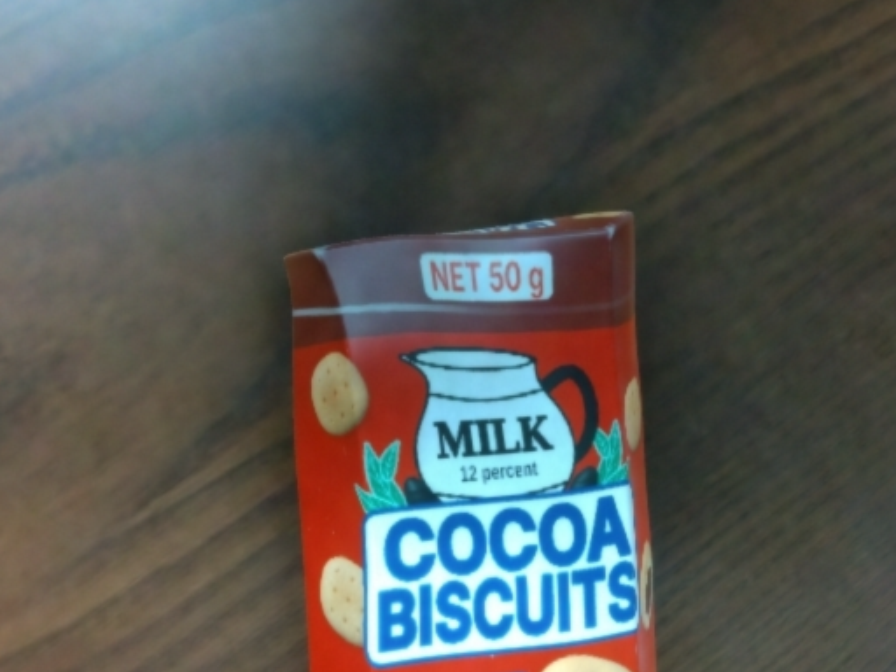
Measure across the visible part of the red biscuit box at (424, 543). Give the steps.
Actual span ≈ 7.2 cm
Endpoints: (302, 550), (649, 531)
Apparent span = sqrt((649 - 302)^2 + (550 - 531)^2) = 348 px
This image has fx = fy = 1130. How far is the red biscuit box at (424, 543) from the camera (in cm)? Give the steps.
Depth = focal length * actual span / apparent span = 1130 * 7.2 / 348 = 23.4 cm
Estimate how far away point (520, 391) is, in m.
0.217
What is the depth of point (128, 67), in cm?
23.8
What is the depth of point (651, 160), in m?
0.271
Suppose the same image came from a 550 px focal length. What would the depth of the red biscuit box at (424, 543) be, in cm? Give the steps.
Depth = focal length * actual span / apparent span = 550 * 7.2 / 348 = 11.4 cm
